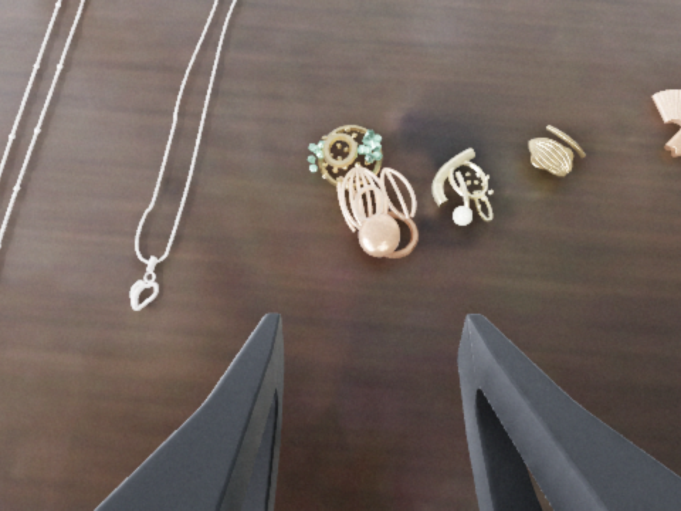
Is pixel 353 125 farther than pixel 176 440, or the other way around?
pixel 353 125

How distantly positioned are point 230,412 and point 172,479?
0.01 metres

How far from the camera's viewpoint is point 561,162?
21.7cm

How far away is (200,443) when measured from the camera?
0.07 m

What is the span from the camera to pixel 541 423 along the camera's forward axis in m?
0.07

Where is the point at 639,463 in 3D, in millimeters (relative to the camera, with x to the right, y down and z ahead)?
(36, 25, 66)

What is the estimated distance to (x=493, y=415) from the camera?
103mm

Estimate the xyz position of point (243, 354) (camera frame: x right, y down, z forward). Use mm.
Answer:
(-17, 17, 92)

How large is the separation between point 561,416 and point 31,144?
0.735ft

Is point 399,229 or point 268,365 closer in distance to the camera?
point 268,365

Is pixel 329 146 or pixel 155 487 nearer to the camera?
pixel 155 487

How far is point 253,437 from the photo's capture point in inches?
3.06

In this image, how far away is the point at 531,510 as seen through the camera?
3.74 inches

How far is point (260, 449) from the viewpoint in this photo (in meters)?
0.10

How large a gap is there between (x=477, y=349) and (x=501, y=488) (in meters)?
0.03

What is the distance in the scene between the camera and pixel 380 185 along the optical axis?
8.43 inches
